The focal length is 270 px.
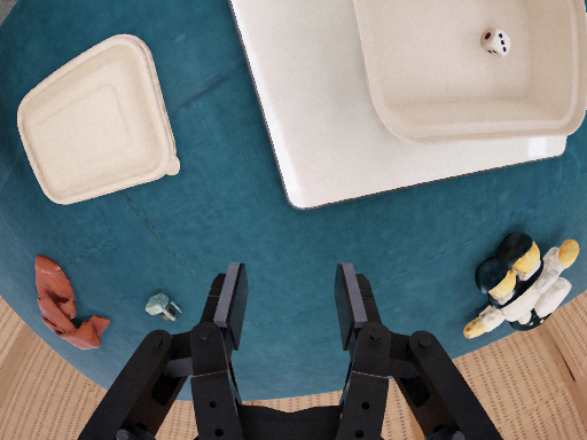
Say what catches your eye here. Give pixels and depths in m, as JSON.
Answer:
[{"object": "small white die", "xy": [492, 38], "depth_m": 0.118}, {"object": "reddish brown cloth", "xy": [60, 299], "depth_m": 0.294}, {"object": "small pencil sharpener", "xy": [154, 305], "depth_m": 0.261}]

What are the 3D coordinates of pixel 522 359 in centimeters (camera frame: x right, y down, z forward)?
(70.0, 42.6, 53.8)

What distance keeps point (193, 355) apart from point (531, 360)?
95.6 centimetres

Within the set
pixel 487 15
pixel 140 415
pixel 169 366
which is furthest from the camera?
pixel 487 15

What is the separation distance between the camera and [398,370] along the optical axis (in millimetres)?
88

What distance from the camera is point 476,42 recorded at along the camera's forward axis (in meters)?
0.136

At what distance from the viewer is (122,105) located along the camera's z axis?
163 millimetres

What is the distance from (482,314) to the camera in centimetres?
29.1

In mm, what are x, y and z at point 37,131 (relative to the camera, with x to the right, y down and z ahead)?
(-243, -84, 164)

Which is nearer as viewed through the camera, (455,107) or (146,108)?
(455,107)

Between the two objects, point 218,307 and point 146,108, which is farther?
point 146,108

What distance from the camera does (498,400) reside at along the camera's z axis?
0.486 metres

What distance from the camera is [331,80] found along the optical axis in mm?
160

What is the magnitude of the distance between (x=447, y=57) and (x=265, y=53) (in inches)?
5.00

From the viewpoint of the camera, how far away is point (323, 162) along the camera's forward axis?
19.2 centimetres

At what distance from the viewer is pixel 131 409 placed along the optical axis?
60 millimetres

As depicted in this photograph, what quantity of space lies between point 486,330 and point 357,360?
1.082 feet

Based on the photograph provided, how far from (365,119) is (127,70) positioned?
0.579 feet
